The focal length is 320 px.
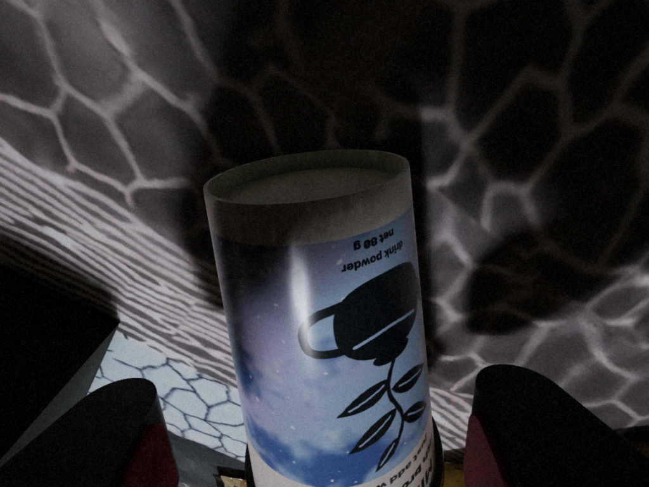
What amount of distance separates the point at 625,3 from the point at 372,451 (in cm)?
13.4

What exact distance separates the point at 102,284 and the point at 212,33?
135mm

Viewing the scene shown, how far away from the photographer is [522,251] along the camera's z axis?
12.3 cm

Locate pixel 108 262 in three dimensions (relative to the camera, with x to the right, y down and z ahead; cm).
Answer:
(-10.5, 0.9, 15.6)

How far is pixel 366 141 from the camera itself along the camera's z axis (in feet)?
0.353

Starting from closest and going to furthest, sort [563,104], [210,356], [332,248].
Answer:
1. [332,248]
2. [563,104]
3. [210,356]

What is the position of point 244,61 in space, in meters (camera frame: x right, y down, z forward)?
(-0.025, -0.056, 0.099)

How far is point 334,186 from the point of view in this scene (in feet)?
0.298

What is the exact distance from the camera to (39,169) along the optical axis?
0.131m

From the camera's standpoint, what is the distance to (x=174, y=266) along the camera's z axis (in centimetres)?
15.1

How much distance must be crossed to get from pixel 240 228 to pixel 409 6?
76 millimetres

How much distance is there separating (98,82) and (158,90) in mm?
21

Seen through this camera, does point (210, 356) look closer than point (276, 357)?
No

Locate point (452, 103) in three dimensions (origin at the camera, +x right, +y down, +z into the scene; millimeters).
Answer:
(39, -43, 98)

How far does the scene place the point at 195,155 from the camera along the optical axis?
0.389ft

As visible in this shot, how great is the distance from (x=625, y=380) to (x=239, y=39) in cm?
22.1

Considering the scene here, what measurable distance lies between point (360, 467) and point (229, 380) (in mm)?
132

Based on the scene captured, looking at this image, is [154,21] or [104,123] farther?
[104,123]

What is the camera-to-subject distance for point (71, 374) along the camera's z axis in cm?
15.2

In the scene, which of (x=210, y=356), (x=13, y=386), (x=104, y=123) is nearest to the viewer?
(x=104, y=123)

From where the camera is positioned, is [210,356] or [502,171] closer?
[502,171]

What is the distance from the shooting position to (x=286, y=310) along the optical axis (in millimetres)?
72

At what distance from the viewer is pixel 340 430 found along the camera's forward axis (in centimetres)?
8.4
